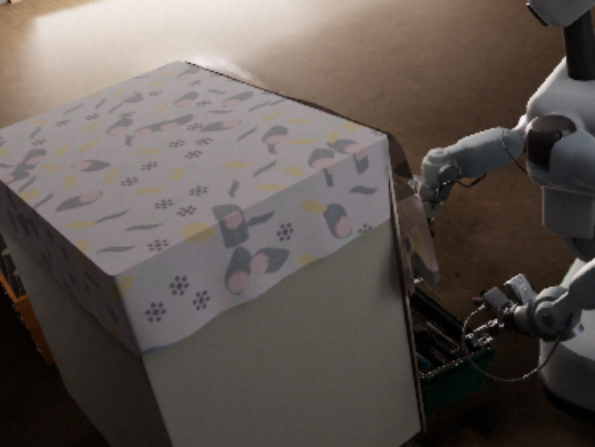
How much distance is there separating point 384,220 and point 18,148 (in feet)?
2.659

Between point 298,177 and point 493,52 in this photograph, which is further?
point 493,52

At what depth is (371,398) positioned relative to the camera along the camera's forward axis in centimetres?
171.4

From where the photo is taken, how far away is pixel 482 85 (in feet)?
11.417

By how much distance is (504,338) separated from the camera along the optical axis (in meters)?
2.296

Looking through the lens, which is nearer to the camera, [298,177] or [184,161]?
[298,177]

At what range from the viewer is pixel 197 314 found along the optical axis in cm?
135.3

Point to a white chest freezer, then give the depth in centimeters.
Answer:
(266, 326), 147.3 centimeters

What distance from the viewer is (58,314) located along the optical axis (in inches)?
70.62

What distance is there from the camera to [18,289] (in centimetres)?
242.1

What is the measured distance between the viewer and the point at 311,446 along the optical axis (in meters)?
1.649

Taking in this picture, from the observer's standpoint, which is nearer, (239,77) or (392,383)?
(392,383)

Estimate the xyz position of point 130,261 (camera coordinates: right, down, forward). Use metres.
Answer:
(-0.258, 0.059, 1.271)

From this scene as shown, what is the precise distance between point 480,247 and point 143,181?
4.768ft

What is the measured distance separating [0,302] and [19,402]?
466 mm

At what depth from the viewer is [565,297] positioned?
1583mm

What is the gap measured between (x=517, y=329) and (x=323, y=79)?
7.140 ft

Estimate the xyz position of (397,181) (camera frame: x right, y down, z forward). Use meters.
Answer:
(0.189, -0.079, 1.544)
